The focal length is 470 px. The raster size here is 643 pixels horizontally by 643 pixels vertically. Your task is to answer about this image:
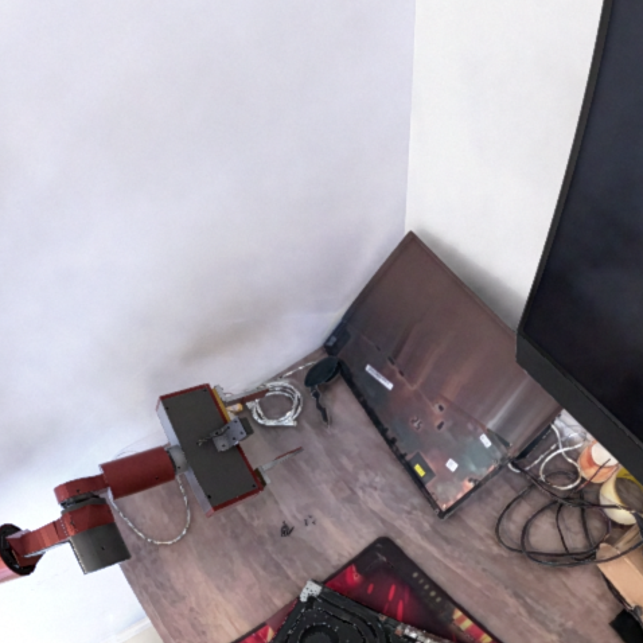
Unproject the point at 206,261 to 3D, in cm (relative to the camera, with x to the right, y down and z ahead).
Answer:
(-14.1, -7.0, 56.0)

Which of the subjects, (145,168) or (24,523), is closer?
(145,168)

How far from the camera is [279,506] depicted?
0.65 m

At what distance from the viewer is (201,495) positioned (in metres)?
0.54

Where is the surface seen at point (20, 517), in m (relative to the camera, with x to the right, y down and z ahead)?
(-0.482, 0.325, 0.607)

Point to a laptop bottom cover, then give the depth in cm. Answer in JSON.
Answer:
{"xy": [467, 386], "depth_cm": 61.9}

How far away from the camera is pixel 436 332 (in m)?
0.67

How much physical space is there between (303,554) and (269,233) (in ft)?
1.44

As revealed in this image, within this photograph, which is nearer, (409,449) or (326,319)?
(409,449)

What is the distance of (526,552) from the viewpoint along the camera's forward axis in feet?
1.80

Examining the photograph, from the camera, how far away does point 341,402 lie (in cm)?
75.5

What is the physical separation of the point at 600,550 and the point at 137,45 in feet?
2.63

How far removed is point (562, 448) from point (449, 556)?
0.25 m

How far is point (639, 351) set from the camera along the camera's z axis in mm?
319

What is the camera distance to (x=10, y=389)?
0.48 meters

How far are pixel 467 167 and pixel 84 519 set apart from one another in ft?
2.09

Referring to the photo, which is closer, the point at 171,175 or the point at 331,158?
the point at 171,175

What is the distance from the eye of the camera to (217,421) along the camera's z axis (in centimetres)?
59.4
